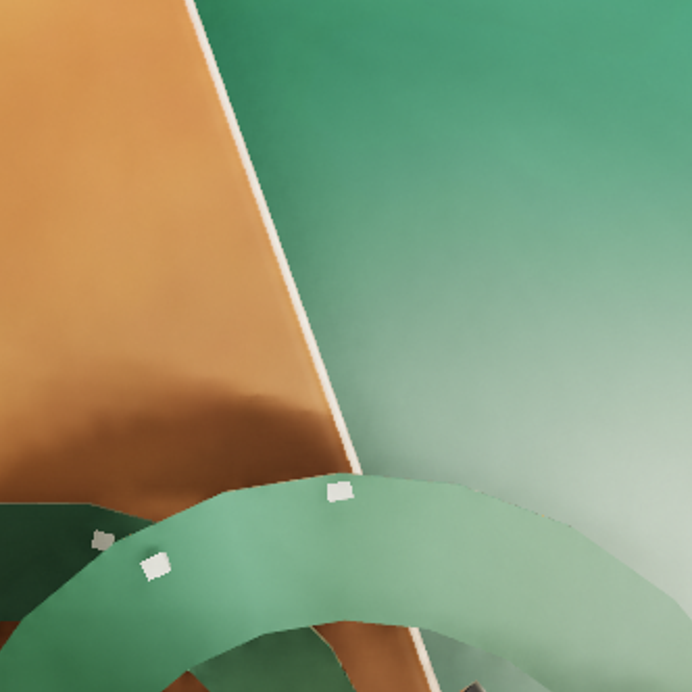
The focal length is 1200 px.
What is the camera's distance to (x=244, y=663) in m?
0.110

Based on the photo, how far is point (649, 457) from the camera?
177mm

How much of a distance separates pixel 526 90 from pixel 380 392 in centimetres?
5.0

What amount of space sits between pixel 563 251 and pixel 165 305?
0.268ft

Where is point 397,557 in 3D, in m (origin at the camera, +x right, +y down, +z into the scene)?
(0.004, 0.016, 0.089)

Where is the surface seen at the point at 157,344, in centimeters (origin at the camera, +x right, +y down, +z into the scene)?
(-1.8, 0.0, 11.4)

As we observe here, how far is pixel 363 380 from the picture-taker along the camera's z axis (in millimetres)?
178

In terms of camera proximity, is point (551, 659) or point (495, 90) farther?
point (495, 90)

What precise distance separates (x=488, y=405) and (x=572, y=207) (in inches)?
1.26

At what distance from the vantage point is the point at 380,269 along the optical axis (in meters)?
0.178

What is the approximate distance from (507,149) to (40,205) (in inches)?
3.35

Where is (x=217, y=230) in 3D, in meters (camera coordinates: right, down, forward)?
(-0.012, -0.011, 0.114)

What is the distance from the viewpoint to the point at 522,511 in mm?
89

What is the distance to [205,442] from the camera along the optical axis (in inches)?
4.48

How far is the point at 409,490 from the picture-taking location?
89 millimetres

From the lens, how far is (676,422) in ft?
0.582

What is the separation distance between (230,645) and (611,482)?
101mm

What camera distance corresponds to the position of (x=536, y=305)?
178 mm

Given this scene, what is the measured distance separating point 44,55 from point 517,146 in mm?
84

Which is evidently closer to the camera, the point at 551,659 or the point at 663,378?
the point at 551,659
